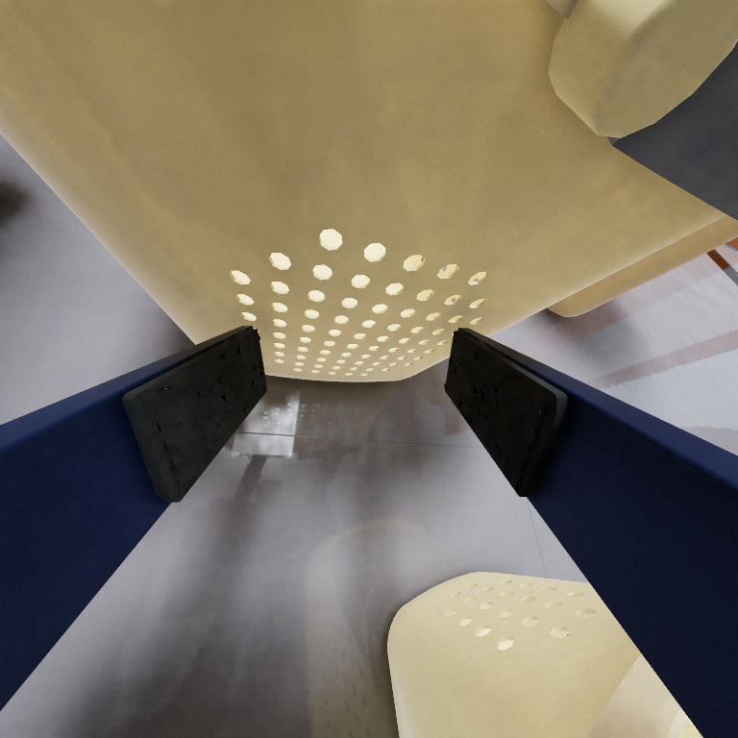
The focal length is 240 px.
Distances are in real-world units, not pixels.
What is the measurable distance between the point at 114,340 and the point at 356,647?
22.7 cm

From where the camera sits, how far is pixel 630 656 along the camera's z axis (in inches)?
2.41

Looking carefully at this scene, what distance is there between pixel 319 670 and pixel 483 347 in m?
0.17

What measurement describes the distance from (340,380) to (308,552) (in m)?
0.10

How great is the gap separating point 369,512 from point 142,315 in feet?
0.66

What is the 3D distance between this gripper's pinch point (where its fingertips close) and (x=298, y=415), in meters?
0.10

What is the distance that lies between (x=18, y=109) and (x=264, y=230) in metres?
0.04

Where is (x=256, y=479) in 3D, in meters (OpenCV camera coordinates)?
(-0.068, 0.067, 0.142)

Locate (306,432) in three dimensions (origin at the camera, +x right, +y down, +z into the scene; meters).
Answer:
(-0.044, 0.044, 0.163)

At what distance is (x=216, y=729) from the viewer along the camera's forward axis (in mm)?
100

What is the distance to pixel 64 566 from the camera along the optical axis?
0.03 meters

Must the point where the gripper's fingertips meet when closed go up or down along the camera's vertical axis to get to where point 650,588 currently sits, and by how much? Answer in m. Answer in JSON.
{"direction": "down", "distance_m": 0.031}

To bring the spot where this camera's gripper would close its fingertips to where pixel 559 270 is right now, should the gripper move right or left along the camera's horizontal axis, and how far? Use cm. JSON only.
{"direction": "right", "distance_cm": 6.0}

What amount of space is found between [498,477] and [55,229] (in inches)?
15.00

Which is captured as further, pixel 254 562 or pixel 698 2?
pixel 254 562

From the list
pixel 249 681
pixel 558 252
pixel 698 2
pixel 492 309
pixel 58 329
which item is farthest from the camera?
pixel 58 329

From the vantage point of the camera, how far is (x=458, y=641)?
0.09 meters

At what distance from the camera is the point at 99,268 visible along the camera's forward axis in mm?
164

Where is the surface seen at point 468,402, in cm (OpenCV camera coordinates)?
(3.2, 1.1, 7.5)

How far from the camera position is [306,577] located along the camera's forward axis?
0.13 metres

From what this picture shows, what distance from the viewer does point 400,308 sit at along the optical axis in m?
0.08

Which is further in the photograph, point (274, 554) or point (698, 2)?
point (274, 554)

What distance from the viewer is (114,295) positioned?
0.16m

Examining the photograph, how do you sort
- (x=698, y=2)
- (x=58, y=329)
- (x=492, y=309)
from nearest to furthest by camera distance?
(x=698, y=2) → (x=492, y=309) → (x=58, y=329)

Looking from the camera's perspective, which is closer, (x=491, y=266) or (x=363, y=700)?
(x=491, y=266)

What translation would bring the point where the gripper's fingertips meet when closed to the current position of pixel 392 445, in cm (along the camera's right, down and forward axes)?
(2.3, 6.1, 8.9)

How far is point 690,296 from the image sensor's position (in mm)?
670
